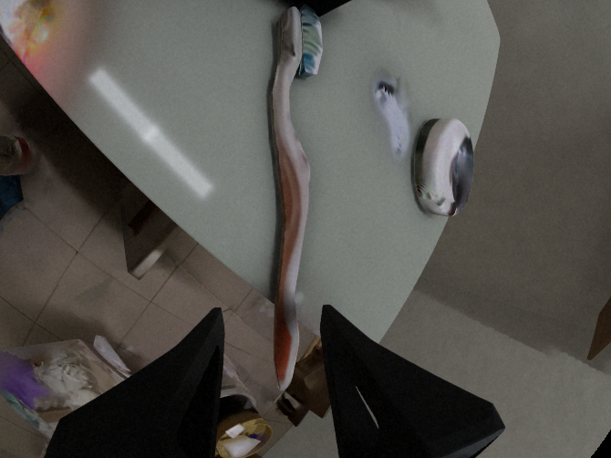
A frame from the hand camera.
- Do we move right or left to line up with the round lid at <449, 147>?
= right
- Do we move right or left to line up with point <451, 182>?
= right
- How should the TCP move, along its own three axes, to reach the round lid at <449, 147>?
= right by 11.6 cm, up by 5.8 cm, forward by 7.2 cm
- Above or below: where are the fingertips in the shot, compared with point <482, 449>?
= above
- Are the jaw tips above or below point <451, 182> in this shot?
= below
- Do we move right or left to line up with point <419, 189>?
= right
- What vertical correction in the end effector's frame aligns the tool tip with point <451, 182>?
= up by 3.4 cm
